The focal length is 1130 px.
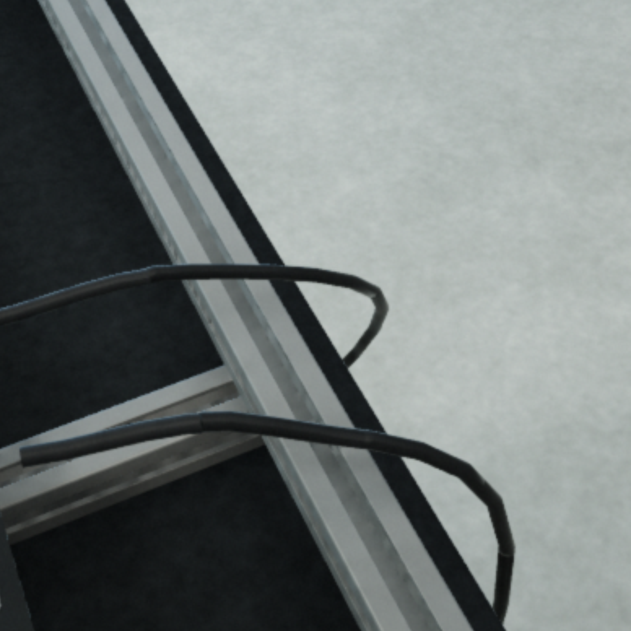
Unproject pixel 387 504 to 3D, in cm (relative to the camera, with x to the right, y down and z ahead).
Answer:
(1.7, 4.5, 27.2)

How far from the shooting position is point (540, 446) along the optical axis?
3.524 feet

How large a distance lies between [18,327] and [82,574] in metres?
0.09

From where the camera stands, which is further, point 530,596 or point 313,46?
point 313,46

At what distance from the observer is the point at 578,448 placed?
1.07 m

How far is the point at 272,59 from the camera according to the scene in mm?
1464

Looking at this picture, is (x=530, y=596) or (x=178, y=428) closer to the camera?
(x=178, y=428)

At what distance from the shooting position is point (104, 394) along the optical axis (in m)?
0.34

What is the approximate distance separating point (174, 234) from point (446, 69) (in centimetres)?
116.5

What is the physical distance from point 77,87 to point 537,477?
724 millimetres

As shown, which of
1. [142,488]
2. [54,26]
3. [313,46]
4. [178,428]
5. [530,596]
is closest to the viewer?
[178,428]

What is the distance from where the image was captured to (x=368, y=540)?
10.73 inches

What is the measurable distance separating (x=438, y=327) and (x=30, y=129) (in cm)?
78.7

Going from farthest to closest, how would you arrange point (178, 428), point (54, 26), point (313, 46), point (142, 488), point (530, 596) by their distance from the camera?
1. point (313, 46)
2. point (530, 596)
3. point (54, 26)
4. point (142, 488)
5. point (178, 428)

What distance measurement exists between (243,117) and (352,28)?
0.741 feet

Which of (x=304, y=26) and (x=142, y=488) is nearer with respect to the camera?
(x=142, y=488)

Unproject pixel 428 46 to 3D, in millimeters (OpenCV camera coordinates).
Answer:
(148, -353, 1472)

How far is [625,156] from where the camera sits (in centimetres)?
132.6

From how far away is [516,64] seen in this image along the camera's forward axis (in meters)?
1.44

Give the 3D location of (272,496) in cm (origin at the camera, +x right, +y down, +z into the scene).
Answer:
(-1.2, 5.1, 31.8)

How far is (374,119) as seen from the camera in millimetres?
1381

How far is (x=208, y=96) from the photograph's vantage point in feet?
4.65

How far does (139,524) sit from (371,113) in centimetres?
112.5
